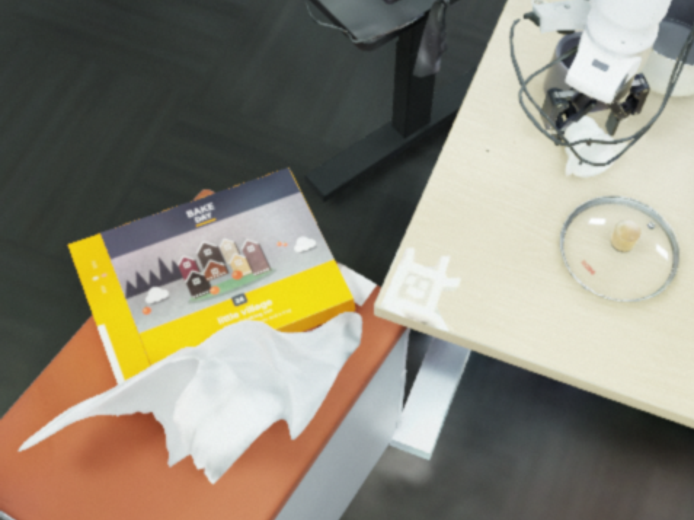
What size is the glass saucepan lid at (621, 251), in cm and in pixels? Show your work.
True size: about 16.8 cm
Opposite edges: (576, 206), (661, 291)
Size in pixels = sqrt((661 - 576)^2 + (291 - 206)^2) = 120 px
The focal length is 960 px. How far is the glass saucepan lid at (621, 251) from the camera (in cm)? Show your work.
Distance = focal length * true size / size in pixels = 960 * 16.8 / 120 = 134.4 cm
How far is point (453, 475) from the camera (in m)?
1.94
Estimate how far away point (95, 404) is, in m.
1.16
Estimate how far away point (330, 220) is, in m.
2.17
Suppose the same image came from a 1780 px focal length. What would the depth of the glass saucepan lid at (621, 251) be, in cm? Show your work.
Distance = focal length * true size / size in pixels = 1780 * 16.8 / 120 = 249.2 cm
